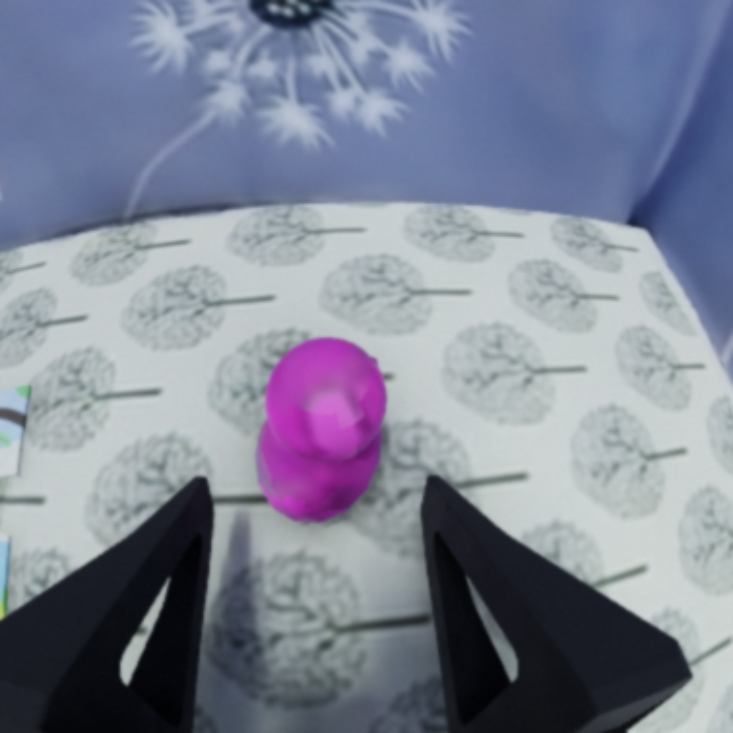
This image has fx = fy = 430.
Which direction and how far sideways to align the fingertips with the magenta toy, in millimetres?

6mm right

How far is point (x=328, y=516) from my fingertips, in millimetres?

18mm

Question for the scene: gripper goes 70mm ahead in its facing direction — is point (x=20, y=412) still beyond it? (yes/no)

no

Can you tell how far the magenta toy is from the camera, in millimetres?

120mm

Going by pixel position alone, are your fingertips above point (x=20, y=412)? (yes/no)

no

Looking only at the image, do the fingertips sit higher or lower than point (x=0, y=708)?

higher

